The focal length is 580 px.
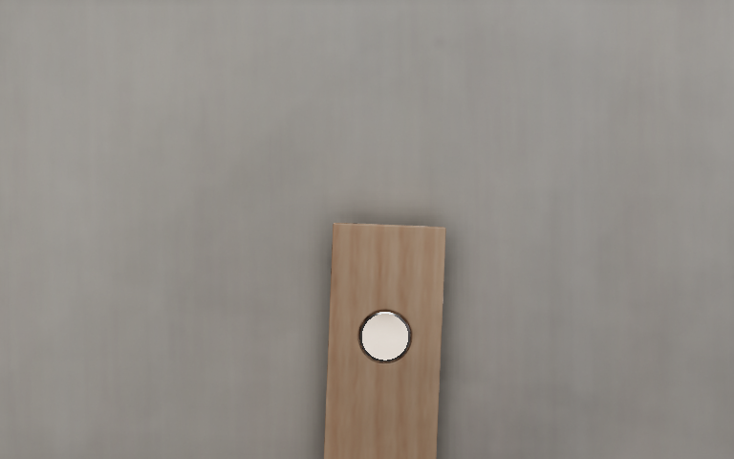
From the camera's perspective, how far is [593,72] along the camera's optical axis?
96 mm

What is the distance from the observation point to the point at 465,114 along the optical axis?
3.80 inches

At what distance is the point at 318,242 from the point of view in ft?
0.32

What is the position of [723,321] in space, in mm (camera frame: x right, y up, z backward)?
(59, -15, -97)

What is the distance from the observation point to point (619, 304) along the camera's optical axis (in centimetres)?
9.7

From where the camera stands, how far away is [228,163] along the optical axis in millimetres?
97

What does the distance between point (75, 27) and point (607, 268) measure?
97mm

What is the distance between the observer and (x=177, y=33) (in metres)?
0.10

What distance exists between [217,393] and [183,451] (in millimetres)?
11

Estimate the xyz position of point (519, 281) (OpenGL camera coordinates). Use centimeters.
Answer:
(2.5, -0.9, -9.7)

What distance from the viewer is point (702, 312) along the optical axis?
0.10m

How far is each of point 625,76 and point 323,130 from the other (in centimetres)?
5.1

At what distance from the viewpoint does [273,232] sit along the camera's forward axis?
0.10 m

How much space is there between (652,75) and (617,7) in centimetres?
1.3
